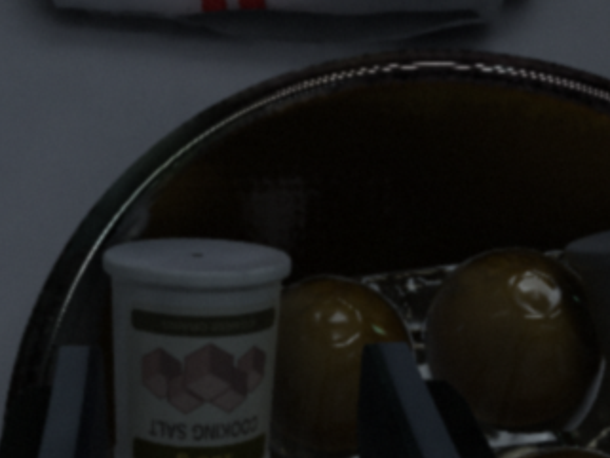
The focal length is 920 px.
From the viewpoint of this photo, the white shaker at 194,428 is 0.205 meters away.
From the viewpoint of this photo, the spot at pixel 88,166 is 0.325 meters away.
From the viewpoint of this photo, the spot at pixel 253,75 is 0.344 meters away.
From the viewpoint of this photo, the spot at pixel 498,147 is 0.263 meters away.
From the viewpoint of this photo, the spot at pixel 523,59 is 0.250 meters away.
